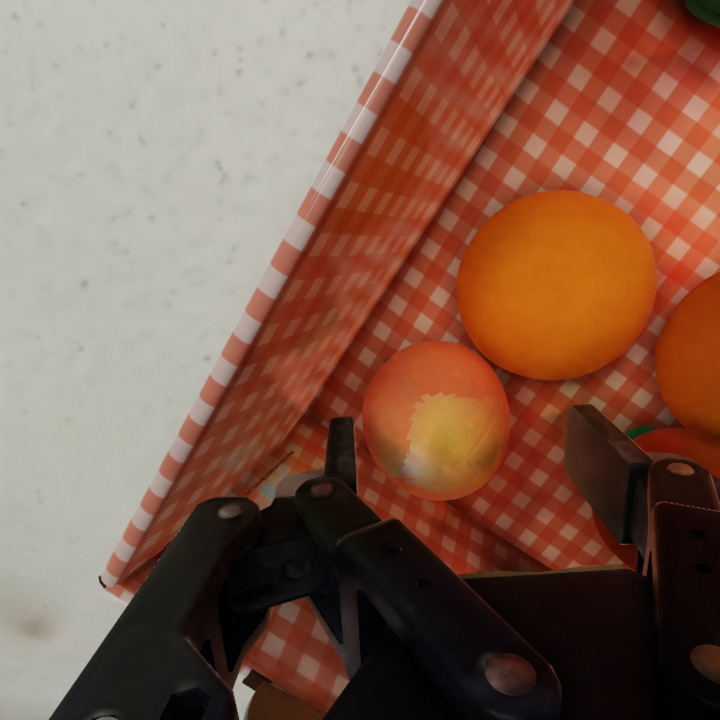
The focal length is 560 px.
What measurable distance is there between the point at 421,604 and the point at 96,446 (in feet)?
0.667

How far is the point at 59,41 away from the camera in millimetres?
192

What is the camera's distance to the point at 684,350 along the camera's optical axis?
16.2 centimetres

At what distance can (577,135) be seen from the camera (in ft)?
0.543

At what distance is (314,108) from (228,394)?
0.374 feet

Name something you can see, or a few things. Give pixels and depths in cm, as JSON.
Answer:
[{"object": "small round fruit", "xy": [431, 387], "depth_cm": 15.5}, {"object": "orange", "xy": [542, 253], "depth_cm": 15.1}]

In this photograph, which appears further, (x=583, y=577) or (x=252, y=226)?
(x=252, y=226)

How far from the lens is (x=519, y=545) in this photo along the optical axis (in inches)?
8.29

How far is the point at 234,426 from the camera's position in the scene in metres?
0.133

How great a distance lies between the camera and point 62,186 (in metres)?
0.208

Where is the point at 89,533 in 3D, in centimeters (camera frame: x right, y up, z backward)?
(-12.3, -7.9, -25.8)

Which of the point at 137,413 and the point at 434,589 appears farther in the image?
the point at 137,413

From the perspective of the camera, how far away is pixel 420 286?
187mm

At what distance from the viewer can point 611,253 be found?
150 mm

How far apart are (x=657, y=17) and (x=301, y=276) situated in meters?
0.128

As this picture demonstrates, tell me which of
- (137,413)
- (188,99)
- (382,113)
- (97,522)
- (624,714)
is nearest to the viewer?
(624,714)

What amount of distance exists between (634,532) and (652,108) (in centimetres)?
11.7

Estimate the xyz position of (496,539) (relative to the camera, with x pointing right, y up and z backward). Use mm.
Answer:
(50, -66, -209)
